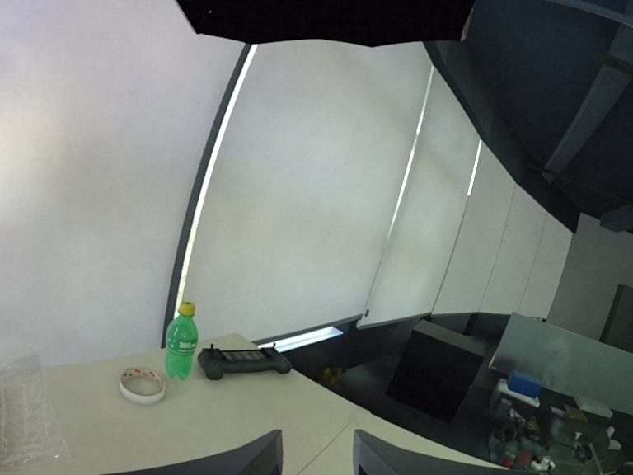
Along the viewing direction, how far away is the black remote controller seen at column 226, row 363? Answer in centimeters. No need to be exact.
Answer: ~57 cm
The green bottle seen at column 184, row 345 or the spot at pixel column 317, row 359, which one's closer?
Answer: the green bottle seen at column 184, row 345
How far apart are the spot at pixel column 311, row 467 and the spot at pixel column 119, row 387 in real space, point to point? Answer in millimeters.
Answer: ~355 mm
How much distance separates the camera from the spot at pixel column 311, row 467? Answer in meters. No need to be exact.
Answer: ~0.38 m
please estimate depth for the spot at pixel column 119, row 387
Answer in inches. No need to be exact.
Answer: ~16 in
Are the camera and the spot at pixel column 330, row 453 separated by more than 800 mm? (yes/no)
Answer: no
